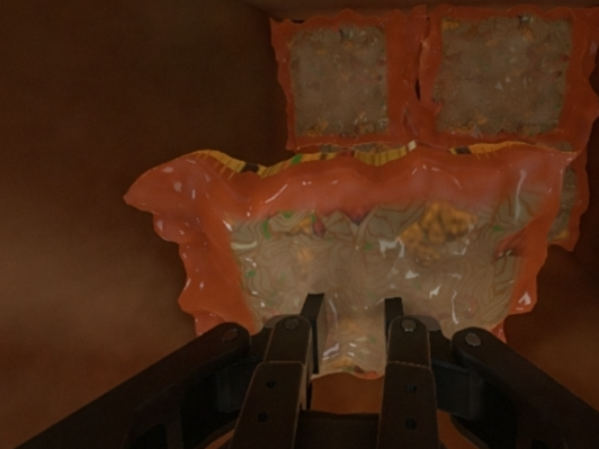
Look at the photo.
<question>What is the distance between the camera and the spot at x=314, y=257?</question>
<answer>5.3 in</answer>
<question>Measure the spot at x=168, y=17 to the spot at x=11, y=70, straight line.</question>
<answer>3.5 in</answer>
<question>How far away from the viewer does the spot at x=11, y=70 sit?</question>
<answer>4.5 in</answer>
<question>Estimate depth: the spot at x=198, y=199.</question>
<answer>5.4 in</answer>
